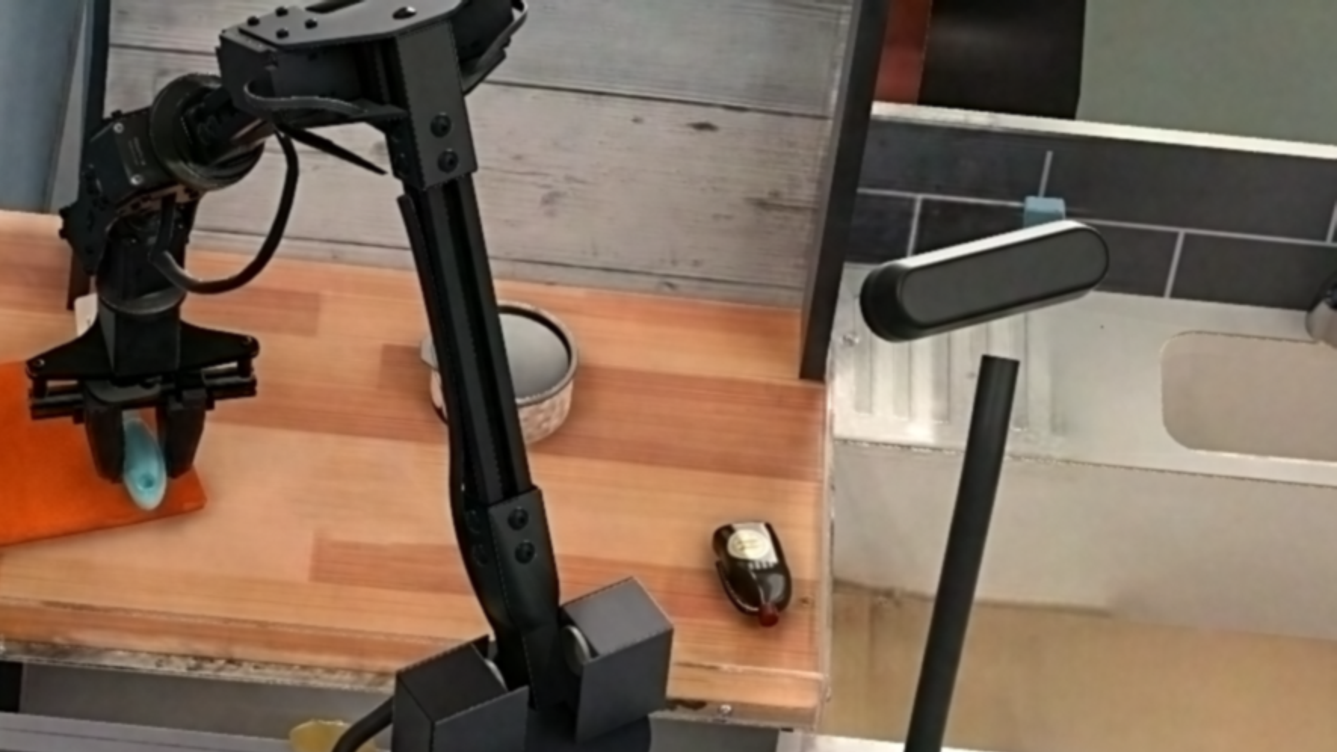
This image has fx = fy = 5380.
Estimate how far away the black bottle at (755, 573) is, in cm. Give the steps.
Actual size ≈ 3.0 cm
Endpoints: (722, 584), (787, 563)
Size in the image = √((787 − 722)² + (584 − 563)²) = 68 px
Depth = focal length × actual size ÷ size in the image = 5380 × 3.0 ÷ 68 = 237.4 cm
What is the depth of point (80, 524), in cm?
236.5
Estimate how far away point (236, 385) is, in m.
2.333
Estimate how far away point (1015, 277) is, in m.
1.909
